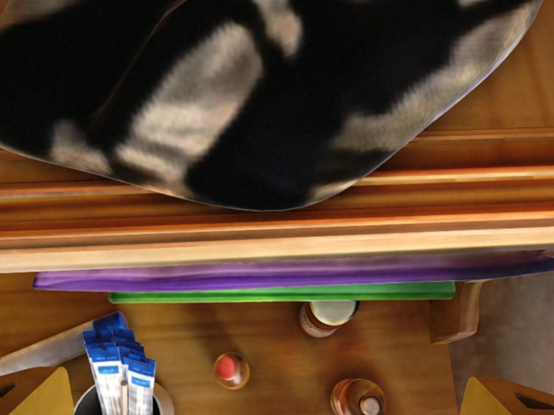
In this photo, of pixel (29, 18) and the pen refills @ (144, 398), the one closer to the camera is pixel (29, 18).
From the look of it, pixel (244, 314) is 21.6 inches from the camera.
Between pixel (388, 98) and pixel (80, 395), the one lying at greater depth is pixel (80, 395).
